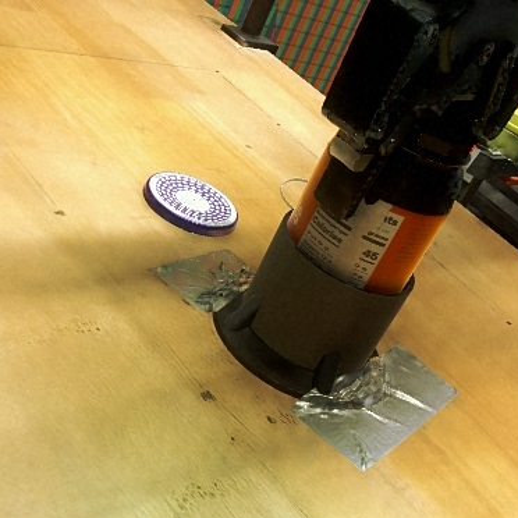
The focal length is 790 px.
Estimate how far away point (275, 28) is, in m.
1.490
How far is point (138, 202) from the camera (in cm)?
50.9
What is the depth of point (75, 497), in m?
0.302
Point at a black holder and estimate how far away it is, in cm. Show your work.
Position in the image: (297, 320)
Endpoints: (251, 281), (375, 348)
Apparent span = sqrt((375 - 251)**2 + (348 - 281)**2) = 141 px
Actual span ~ 7.6 cm
Depth = focal length * actual span / apparent span = 790 * 7.6 / 141 = 42.6 cm
